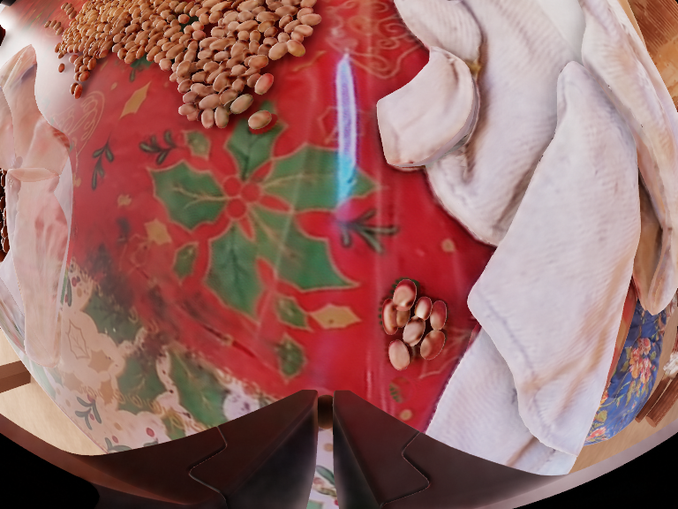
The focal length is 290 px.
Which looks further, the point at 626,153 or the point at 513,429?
the point at 513,429

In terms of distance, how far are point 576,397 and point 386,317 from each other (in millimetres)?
92

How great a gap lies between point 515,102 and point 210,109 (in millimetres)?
117

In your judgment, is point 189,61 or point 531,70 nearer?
point 531,70

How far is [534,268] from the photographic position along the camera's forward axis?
7.7cm

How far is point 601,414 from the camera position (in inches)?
13.15

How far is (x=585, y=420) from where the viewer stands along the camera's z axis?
8.1 cm

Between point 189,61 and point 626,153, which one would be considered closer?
point 626,153

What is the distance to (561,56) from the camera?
0.225 feet

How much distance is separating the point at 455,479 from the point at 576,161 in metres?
0.092

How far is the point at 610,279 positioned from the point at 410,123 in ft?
0.326

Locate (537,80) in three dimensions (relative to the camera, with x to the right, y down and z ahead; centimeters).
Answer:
(7.3, -6.4, 7.6)

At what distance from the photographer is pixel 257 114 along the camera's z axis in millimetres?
97

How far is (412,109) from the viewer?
3.47 inches

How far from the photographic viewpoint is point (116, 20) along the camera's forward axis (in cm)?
10.5

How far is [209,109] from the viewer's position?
10.0 cm

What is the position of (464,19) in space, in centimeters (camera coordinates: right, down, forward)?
(5.2, -9.6, 8.4)
